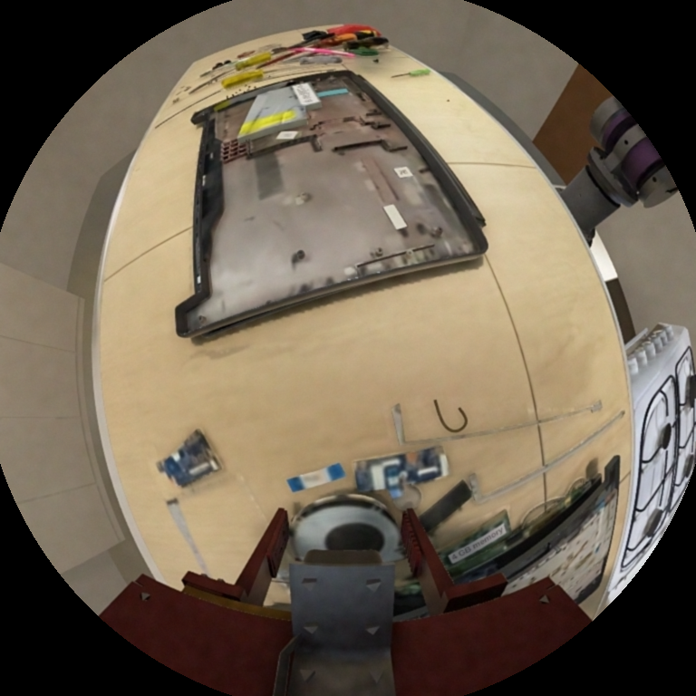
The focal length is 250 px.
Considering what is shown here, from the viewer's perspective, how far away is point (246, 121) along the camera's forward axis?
19.7cm

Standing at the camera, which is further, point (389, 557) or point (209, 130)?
point (209, 130)

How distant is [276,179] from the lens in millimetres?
188

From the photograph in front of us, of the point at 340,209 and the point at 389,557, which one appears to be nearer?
the point at 389,557

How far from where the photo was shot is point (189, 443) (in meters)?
0.16

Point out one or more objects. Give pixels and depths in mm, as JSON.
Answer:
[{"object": "grey optical drive", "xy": [288, 107], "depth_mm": 199}, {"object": "thin silver strip", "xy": [531, 476], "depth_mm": 149}, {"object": "blue circuit board", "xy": [386, 476], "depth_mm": 154}, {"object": "thin grey rod", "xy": [401, 430], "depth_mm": 160}, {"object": "laptop bottom case", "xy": [360, 178], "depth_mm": 185}]

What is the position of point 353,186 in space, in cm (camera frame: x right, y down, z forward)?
(0.5, -13.7, 18.4)

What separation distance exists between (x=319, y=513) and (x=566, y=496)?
0.726ft

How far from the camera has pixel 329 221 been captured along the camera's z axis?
0.18m

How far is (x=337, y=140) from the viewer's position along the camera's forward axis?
196 mm

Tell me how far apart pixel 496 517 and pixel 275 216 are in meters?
0.30

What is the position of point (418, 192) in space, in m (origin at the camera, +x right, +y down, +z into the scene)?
(0.060, -0.132, 0.181)

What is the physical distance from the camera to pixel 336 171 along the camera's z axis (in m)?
0.19

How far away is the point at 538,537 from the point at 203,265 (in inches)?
14.71

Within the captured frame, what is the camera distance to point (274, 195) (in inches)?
7.29

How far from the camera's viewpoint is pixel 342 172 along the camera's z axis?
187 mm

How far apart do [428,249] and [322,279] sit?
8.2cm

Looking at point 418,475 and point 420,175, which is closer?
point 418,475
